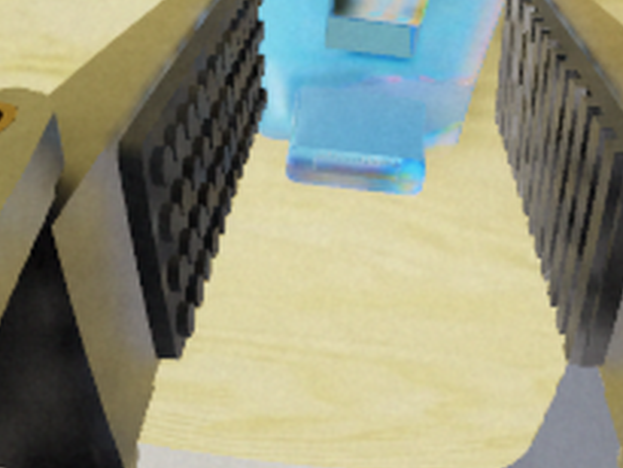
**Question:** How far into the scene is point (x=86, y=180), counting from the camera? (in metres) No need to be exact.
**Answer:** Approximately 0.05 metres.

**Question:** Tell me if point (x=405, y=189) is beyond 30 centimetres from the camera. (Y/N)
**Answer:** N

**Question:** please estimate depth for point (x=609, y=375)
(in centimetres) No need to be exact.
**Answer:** Looks like 6 centimetres.

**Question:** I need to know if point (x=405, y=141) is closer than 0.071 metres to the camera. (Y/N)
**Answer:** N

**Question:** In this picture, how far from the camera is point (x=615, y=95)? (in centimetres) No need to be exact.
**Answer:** Roughly 6 centimetres.

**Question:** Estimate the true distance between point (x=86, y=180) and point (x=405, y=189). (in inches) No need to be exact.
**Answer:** That's roughly 5 inches.

